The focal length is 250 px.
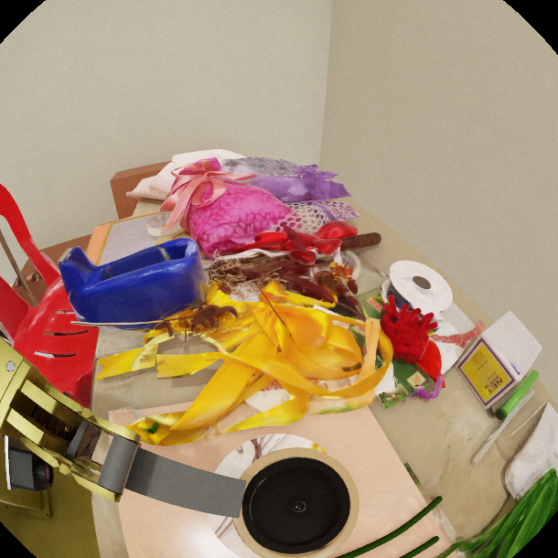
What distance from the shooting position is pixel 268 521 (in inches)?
4.42

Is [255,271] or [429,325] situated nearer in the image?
[429,325]

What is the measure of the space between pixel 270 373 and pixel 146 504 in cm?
17.5

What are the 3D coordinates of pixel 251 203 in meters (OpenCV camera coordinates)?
(-0.050, -0.135, 0.434)

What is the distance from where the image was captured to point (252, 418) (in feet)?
0.65

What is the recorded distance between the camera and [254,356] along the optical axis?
241 millimetres

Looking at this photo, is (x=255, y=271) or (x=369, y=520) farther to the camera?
(x=255, y=271)

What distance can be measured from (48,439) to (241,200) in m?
0.42

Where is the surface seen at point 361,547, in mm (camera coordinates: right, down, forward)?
(71, 223, 113)

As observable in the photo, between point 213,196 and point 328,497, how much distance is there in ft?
1.43

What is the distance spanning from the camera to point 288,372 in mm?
218

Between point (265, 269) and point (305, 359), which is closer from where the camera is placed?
point (305, 359)

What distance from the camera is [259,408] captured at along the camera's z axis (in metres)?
0.22

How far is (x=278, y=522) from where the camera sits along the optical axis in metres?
0.11

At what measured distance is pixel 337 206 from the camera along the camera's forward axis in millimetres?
550

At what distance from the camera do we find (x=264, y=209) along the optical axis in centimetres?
43.9

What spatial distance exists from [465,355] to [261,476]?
0.926ft
